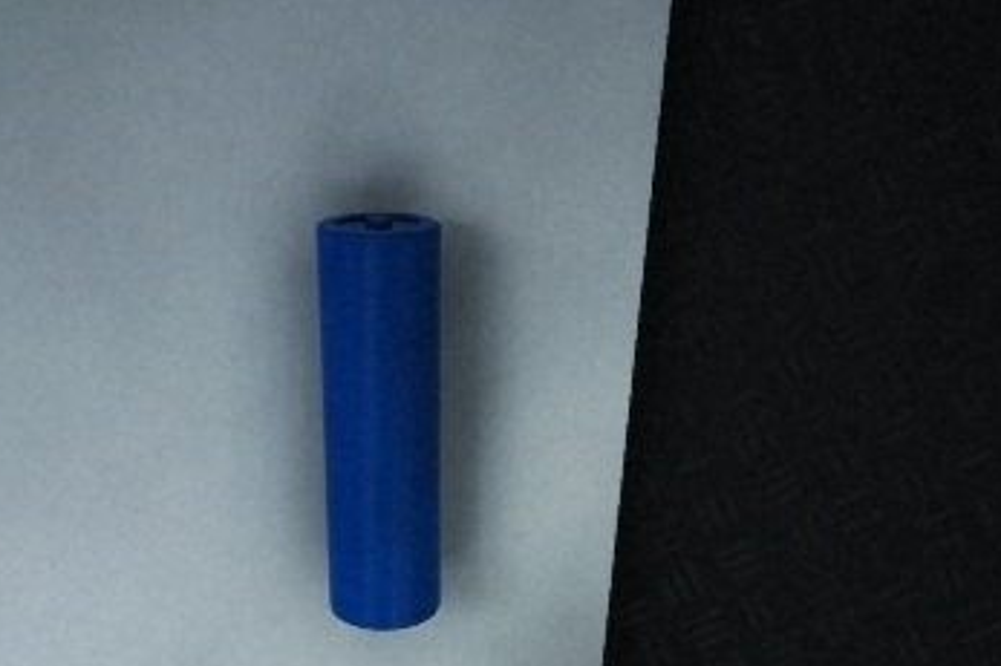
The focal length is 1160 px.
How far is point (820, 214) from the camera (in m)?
0.15
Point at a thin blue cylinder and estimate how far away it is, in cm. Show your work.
Position in the image: (373, 384)
Opposite edges: (377, 214), (377, 630)
Size in pixels = 630 − 214 = 416 px
True size ≈ 5.0 cm
Depth = focal length × true size / size in pixels = 1160 × 5.0 / 416 = 13.9 cm
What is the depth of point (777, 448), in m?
0.16
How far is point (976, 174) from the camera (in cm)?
14.4
